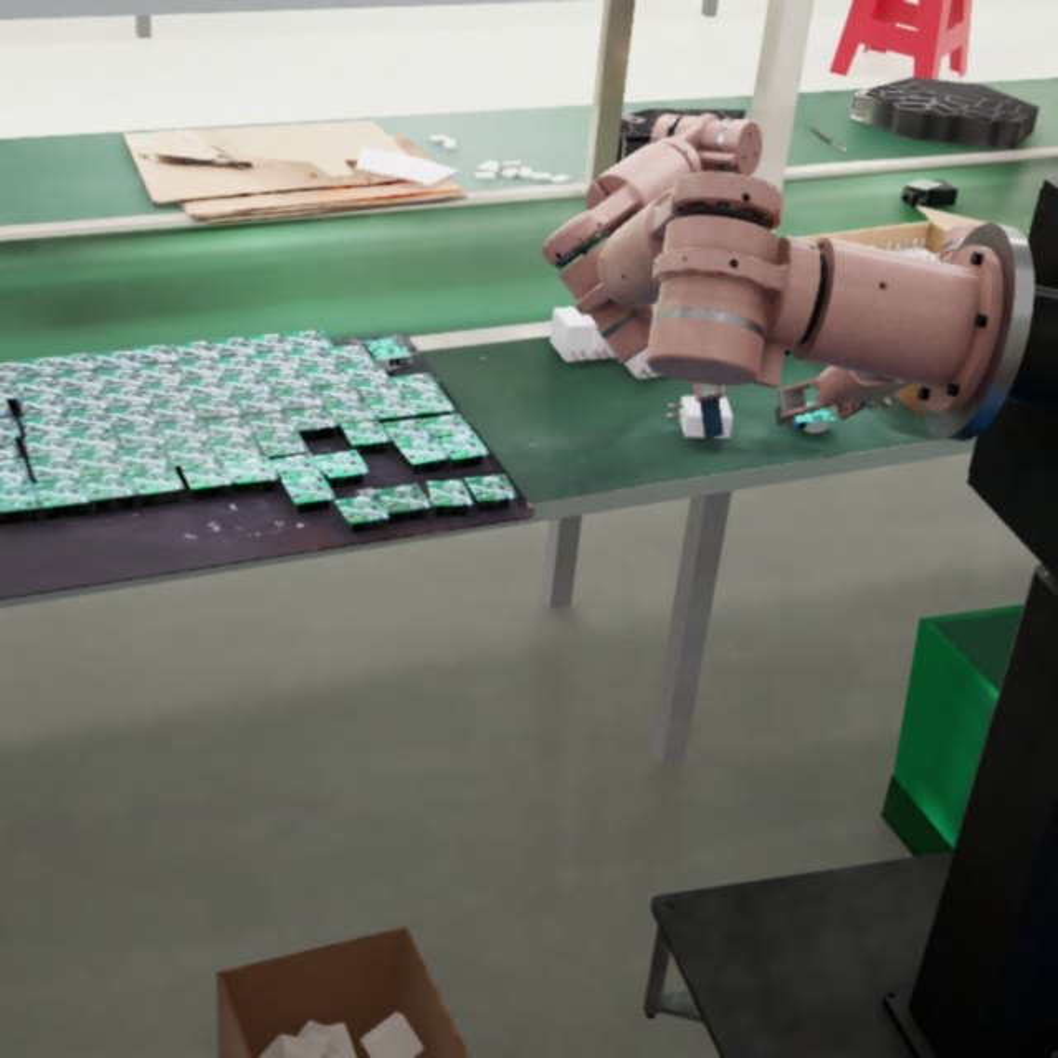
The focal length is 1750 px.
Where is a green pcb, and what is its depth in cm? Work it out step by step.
Position in the image: (242, 471)
Edges: (231, 478), (276, 473)
Span in pixels = √((276 − 231)² + (478 − 473)²) = 45 px
Physical span ≈ 4.6 cm
Distance from the camera = focal length × physical span / span in pixels = 1750 × 4.6 / 45 = 178.9 cm
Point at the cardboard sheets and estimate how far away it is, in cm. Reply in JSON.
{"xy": [318, 154], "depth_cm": 259.3}
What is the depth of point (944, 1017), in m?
1.79
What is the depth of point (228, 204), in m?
2.42
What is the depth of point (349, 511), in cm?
175.5
